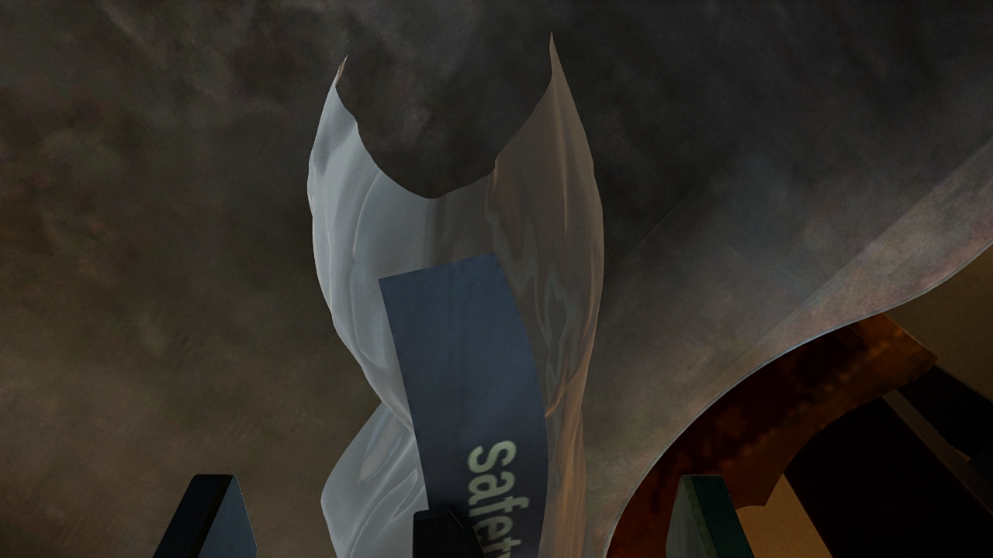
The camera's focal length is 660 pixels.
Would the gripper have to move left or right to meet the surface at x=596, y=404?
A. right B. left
A
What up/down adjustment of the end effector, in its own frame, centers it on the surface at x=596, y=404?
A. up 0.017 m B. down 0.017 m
B
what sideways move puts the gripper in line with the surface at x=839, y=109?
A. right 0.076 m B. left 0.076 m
A
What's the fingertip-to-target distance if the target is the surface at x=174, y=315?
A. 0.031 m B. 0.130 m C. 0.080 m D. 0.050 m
C
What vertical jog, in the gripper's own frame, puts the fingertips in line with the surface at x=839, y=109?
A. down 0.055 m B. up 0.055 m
B
